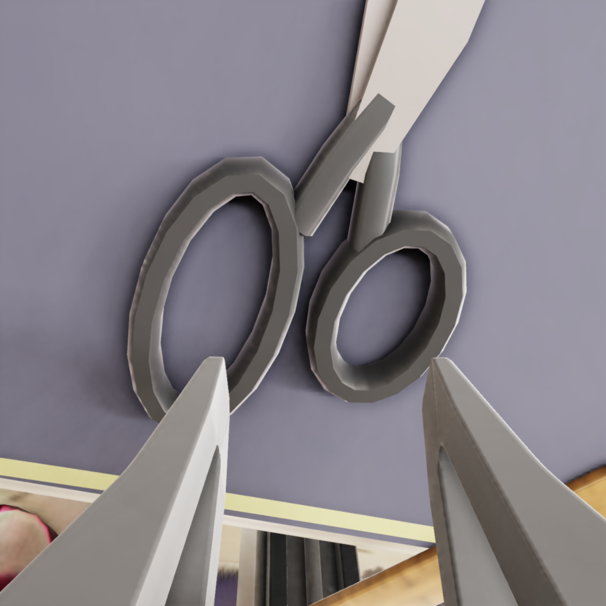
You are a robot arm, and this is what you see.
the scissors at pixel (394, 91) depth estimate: 13.6 centimeters
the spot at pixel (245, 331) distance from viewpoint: 17.4 centimeters
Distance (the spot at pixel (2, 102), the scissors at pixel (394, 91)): 8.7 centimeters
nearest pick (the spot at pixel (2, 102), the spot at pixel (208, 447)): the spot at pixel (208, 447)
